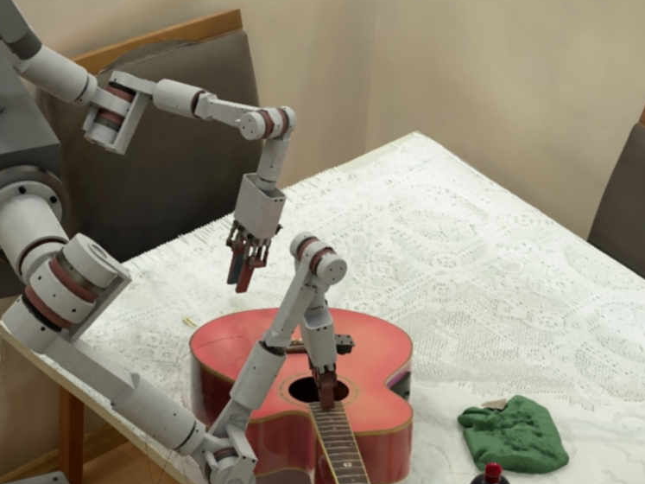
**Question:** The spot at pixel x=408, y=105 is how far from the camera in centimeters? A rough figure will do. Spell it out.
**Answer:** five hundred fifty-two centimetres

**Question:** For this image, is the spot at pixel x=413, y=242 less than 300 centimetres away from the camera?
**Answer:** no

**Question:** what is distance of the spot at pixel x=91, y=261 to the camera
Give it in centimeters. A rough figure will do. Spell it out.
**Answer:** three hundred seventy-four centimetres

